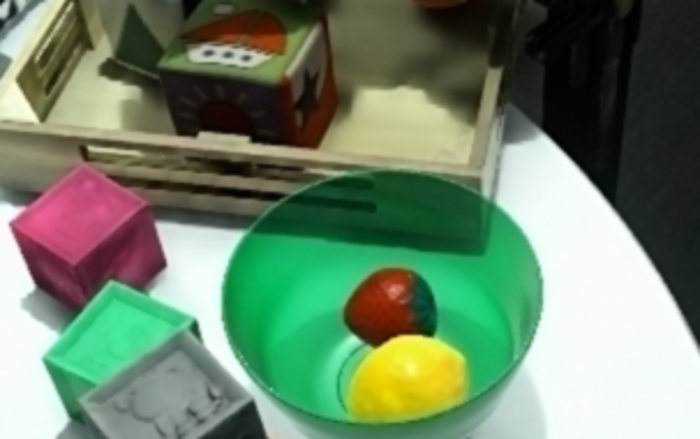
Calculate the distance from the magenta toy block at column 68, row 232 to the spot at column 100, row 347. In cm, please. Return JSON. Answer: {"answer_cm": 8.0}
Need to know the nearer one: the magenta toy block at column 68, row 232 or the spot at column 433, row 417. Return JSON. Answer: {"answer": "spot at column 433, row 417"}
Tell me the distance between the camera and the spot at column 356, row 107. In cm, please. Return JSON. Answer: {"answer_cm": 76.1}
Distance between the spot at column 509, row 114 and the spot at column 433, row 417 please
In cm, please. Return JSON. Answer: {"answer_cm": 29.2}
For this image, is the camera closer to the spot at column 220, row 114 or not, when compared with the spot at column 100, row 347? Return JSON. Answer: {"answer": false}
What's the straight distance from the spot at column 356, row 107 over to the spot at column 220, row 114? In cm, please. Return JSON. Answer: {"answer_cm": 10.1}
How far from the camera would you say the spot at column 377, row 276 is? In cm, please. Return JSON. Answer: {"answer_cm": 61.6}
Quick check: how far is the spot at column 49, row 65 from the spot at column 377, row 276? In cm, please. Return JSON. Answer: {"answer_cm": 28.8}
